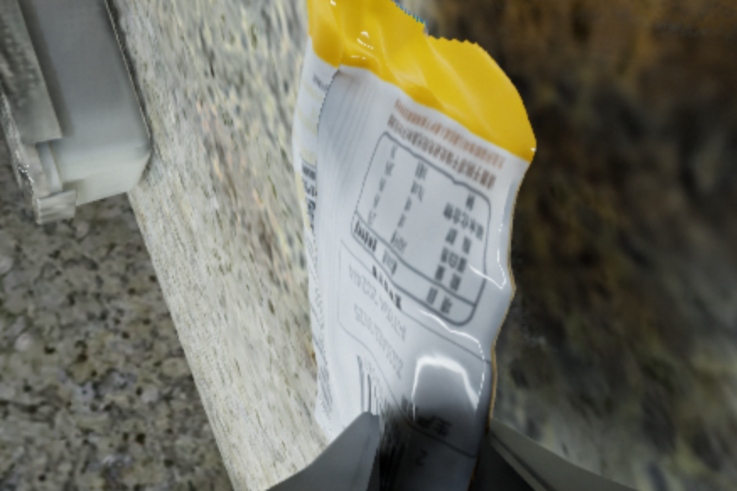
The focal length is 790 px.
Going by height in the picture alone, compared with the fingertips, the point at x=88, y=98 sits higher.
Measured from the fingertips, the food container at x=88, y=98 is 36 cm away.
